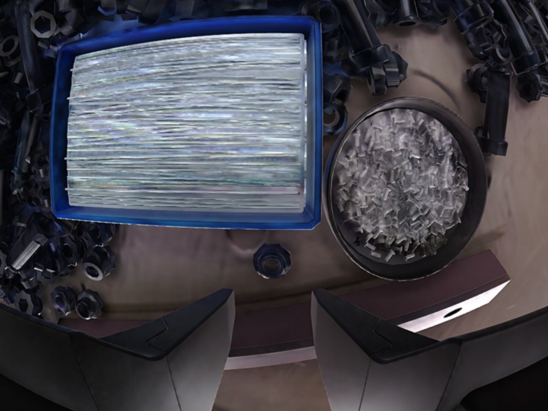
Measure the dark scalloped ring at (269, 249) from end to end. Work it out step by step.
Real span ≈ 1.8 cm
Edges: (252, 260), (290, 260)
Span in the image = 290 - 252 = 38 px
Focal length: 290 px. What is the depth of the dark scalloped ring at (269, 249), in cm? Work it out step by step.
Depth = focal length * real span / span in the image = 290 * 1.8 / 38 = 13.7 cm
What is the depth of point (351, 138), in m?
0.132
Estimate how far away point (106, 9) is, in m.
0.096
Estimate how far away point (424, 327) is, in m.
0.135
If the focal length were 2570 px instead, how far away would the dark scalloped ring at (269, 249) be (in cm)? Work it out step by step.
Depth = focal length * real span / span in the image = 2570 * 1.8 / 38 = 121.7 cm
